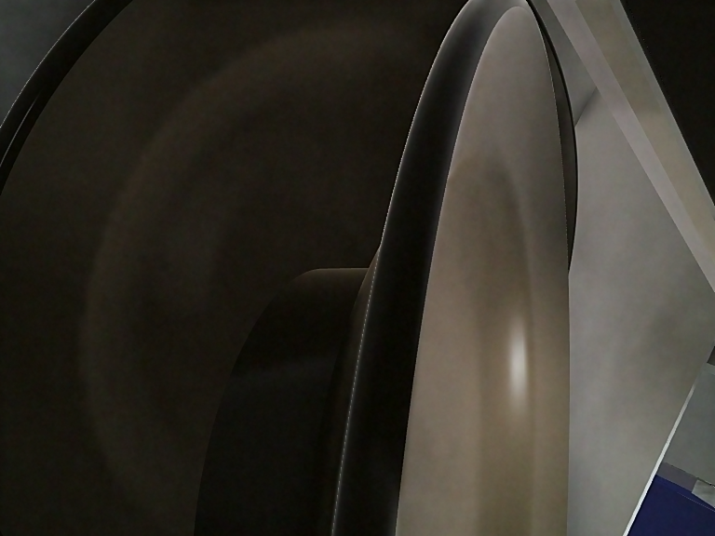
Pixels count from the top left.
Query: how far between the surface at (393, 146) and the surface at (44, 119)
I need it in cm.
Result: Approximately 12.4 cm
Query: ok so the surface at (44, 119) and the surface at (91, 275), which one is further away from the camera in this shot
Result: The surface at (91, 275)
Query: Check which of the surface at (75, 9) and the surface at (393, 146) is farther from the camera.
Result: The surface at (393, 146)
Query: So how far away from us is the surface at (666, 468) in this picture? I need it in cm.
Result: Approximately 91.8 cm
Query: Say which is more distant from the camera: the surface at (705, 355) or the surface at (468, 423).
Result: The surface at (705, 355)
